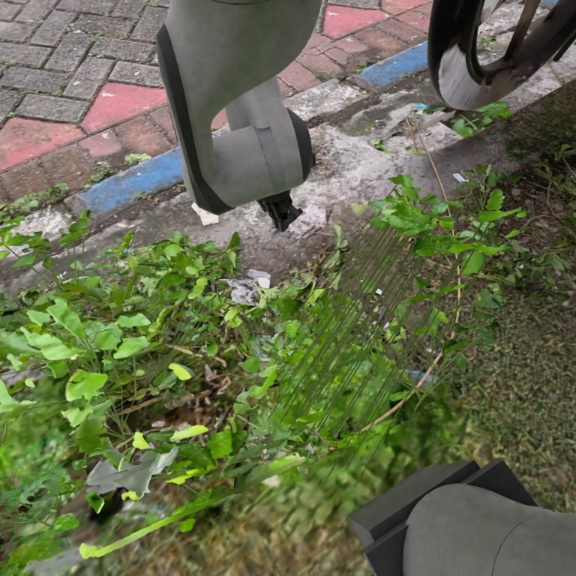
Checking: how far is the weed at x=135, y=343 from my camera right now?
(a) 15.2 cm (b) 33.3 cm

b

I'm wondering how far pixel x=247, y=191 is from the motorcycle at x=461, y=76.
(a) 35.3 cm (b) 24.2 cm (c) 16.6 cm (d) 51.5 cm

d

Work out how far pixel x=229, y=279 is from the camera's viewpoint.
(a) 117.8 cm (b) 71.5 cm

b

Next, the distance between pixel x=229, y=279 and the weed at x=135, y=343.
(a) 18.2 cm (b) 39.0 cm

b

At what distance from the camera does pixel x=437, y=569 appear?
(a) 41.3 cm (b) 26.1 cm

b

Which of pixel x=97, y=482 and the motorcycle at x=461, y=76 is the camera farther from?
(a) the motorcycle at x=461, y=76 (b) pixel x=97, y=482

a

